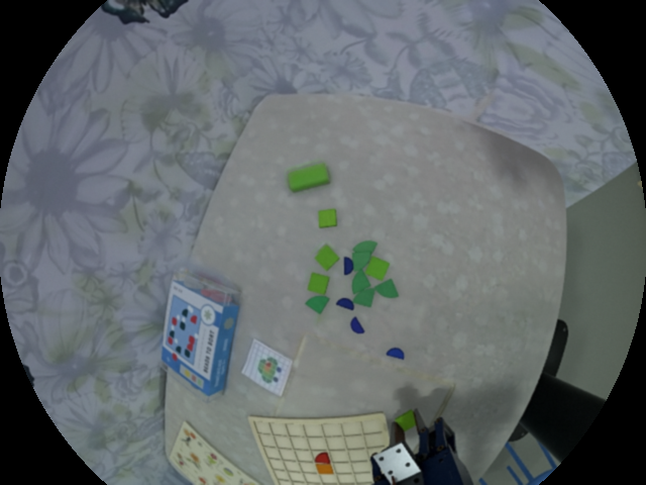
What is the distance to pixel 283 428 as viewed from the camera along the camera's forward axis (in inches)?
10.42

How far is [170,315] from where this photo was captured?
1.046ft

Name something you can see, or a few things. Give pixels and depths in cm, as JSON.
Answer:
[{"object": "small pattern card", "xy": [264, 360], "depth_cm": 29.9}, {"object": "flat rectangular board", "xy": [198, 447], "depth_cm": 28.4}, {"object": "green rectangular block", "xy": [319, 171], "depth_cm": 33.0}]

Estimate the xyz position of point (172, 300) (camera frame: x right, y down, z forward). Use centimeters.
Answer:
(-26.6, 10.2, 32.4)

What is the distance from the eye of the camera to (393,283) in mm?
278

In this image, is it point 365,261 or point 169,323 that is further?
point 169,323

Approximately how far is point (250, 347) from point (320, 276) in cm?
15.9

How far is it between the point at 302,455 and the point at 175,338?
0.293 m

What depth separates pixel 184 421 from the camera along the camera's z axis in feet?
1.000

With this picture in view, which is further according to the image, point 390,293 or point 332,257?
point 332,257

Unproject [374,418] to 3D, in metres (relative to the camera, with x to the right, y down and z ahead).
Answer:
(0.072, 0.244, 0.237)

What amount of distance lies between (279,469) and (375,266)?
1.317 feet

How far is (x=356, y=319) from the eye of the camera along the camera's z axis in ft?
0.919

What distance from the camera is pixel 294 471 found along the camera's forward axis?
0.782 ft

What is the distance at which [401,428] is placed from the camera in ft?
0.665

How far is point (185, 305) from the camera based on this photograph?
12.33 inches

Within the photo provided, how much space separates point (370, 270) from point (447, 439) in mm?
232

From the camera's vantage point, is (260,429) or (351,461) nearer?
(351,461)
